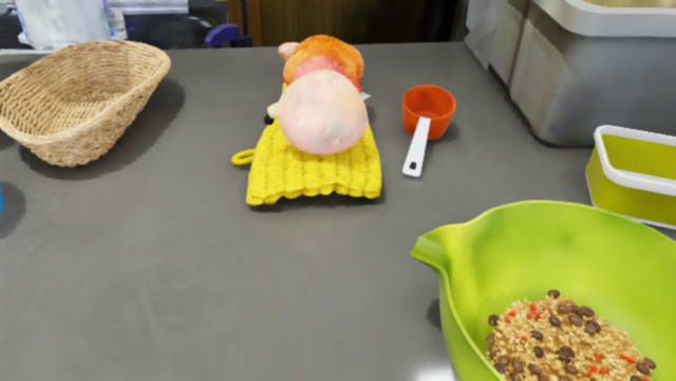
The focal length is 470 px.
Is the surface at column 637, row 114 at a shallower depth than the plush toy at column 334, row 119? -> No.
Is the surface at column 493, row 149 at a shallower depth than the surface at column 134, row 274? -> No.
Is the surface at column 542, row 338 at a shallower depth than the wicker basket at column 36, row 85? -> Yes.
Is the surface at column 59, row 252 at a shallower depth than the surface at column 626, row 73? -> Yes.
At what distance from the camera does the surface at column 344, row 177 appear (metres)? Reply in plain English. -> Close to 0.45 metres.
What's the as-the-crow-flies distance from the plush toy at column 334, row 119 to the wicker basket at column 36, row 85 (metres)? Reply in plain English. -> Estimated: 0.38 metres.
